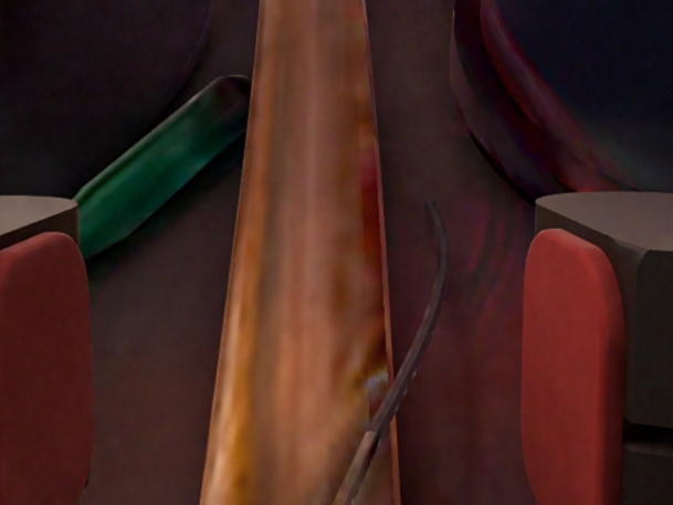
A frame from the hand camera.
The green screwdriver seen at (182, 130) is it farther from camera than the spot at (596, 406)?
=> yes
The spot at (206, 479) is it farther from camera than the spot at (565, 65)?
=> no
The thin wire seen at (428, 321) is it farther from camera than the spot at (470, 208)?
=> no
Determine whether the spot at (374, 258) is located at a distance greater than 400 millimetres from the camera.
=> no
